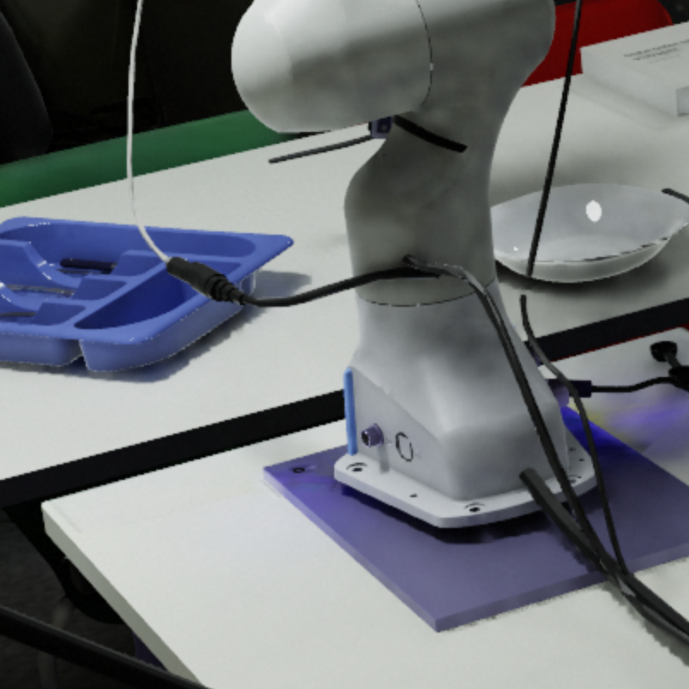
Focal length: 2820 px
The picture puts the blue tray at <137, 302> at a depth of 267 centimeters.
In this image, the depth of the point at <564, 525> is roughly 202 centimeters.
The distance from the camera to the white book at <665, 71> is 318 centimeters.
